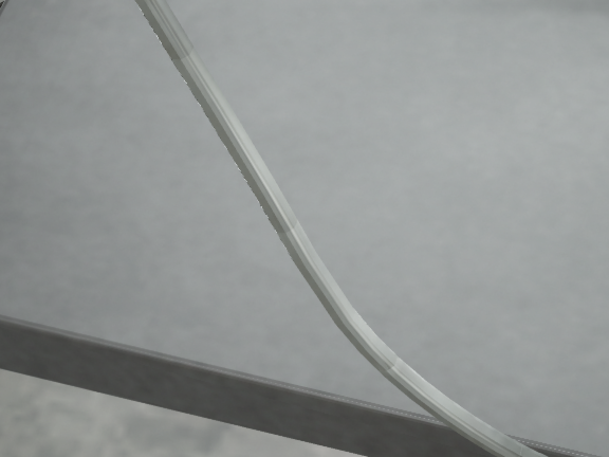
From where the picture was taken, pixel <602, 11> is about 0.862 m away.
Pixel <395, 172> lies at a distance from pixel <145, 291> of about 0.074 m.
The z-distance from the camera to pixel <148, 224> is 0.817 m.
